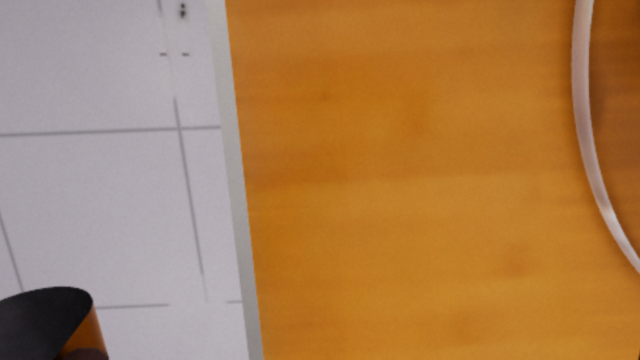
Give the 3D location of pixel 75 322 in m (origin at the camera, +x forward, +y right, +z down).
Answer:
(0.079, -0.040, 0.024)

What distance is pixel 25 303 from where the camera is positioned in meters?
0.086

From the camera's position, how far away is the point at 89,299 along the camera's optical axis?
8.5 cm

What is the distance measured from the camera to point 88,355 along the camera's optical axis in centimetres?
7.5

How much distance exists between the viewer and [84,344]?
7.9 cm

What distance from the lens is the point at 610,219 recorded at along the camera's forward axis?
0.733 feet

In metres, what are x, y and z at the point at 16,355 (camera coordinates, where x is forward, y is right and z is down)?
(0.072, -0.045, 0.026)

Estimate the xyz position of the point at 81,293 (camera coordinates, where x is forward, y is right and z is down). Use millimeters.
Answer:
(87, -43, 21)

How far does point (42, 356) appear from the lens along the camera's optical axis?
7.1 centimetres

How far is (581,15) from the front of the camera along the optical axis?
0.197 meters

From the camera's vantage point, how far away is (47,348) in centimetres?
7.3

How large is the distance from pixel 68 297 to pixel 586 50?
213mm

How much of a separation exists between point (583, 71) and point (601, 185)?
0.057 meters

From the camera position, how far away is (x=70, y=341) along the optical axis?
7.5cm
